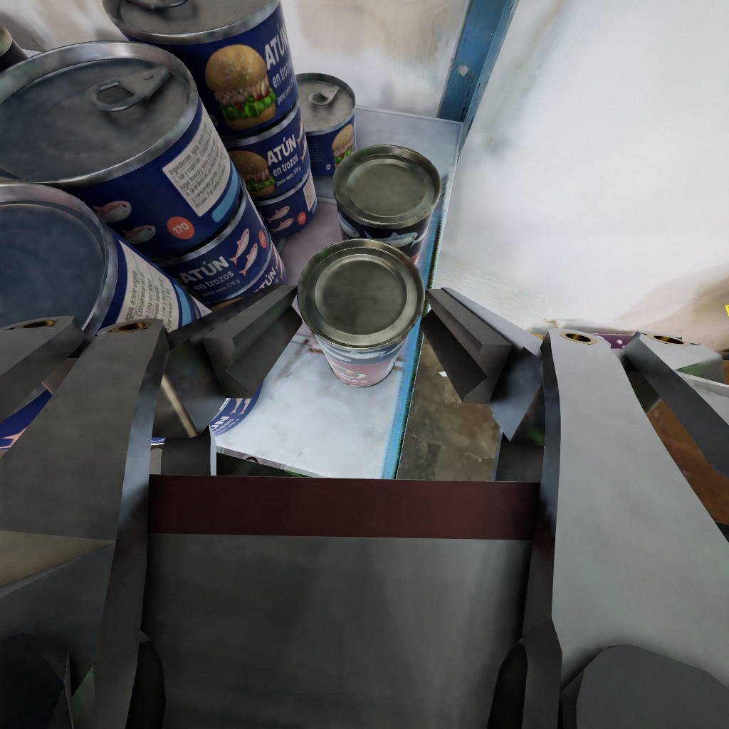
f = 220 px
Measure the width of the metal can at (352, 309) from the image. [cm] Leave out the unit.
5.3
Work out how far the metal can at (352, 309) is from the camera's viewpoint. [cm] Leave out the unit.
9.5
